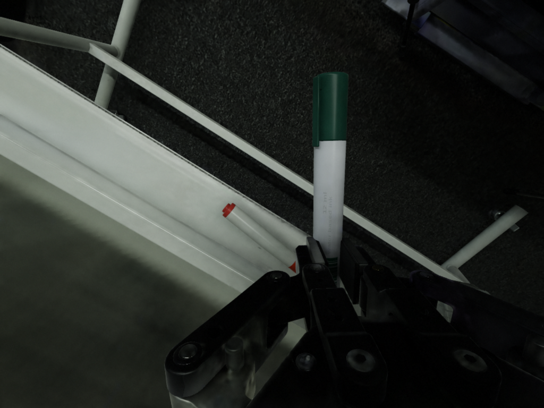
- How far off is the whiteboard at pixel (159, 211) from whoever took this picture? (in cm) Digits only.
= 29.5
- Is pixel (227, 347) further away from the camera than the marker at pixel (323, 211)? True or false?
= False.
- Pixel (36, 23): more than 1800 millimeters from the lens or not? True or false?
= False.
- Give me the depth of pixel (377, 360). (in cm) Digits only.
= 6.1
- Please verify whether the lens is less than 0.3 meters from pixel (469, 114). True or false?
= False.
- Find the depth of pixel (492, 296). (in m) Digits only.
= 0.097
